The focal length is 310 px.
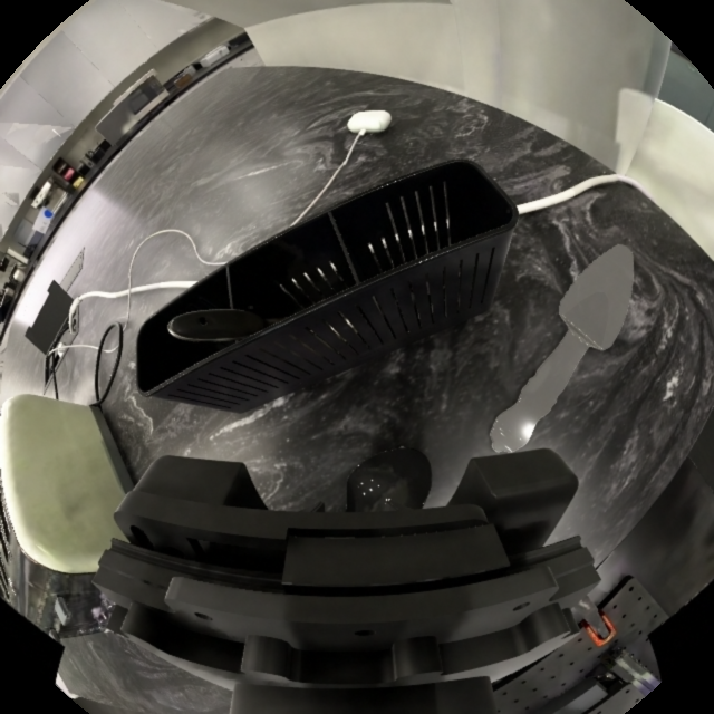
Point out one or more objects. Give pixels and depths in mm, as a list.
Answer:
- dark utensil (219,330): 144 mm
- white rounded case (368,122): 329 mm
- white power cord (598,181): 214 mm
- black cable (96,380): 358 mm
- grey serving utensil (599,312): 201 mm
- black utensil holder (468,279): 171 mm

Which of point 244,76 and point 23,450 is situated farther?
point 244,76

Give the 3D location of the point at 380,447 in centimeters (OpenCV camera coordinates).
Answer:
(1.8, 6.9, 22.7)

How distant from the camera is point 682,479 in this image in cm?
19.0

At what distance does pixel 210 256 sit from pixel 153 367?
21.9 centimetres

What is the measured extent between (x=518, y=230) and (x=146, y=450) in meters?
0.469

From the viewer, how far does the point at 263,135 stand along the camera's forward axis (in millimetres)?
435

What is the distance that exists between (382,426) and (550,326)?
15.9 cm

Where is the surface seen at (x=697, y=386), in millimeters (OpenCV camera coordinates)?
(305, 26, 151)

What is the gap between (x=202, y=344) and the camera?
0.797 feet

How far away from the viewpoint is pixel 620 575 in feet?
0.606

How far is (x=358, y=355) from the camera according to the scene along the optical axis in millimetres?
229

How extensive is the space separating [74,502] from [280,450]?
9.18 inches

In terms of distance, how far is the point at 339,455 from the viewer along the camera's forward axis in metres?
0.234

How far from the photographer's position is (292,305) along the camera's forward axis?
239 millimetres

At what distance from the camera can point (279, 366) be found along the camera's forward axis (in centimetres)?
20.0

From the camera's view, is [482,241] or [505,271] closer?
[482,241]

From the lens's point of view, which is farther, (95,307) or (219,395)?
(95,307)
